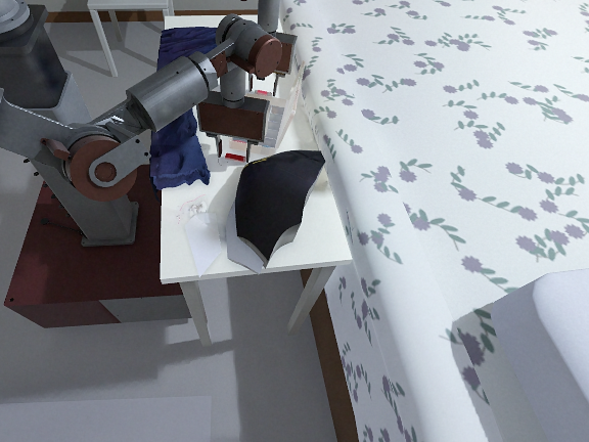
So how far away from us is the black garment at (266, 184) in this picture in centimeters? 70.1 centimeters
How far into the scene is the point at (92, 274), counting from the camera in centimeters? 105.8 centimeters
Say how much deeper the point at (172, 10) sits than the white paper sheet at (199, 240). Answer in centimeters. 148.4 centimeters
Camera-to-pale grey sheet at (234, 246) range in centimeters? 69.1 centimeters
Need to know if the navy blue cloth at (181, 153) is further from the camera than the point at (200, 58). Yep
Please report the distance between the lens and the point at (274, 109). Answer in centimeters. 94.6 centimeters
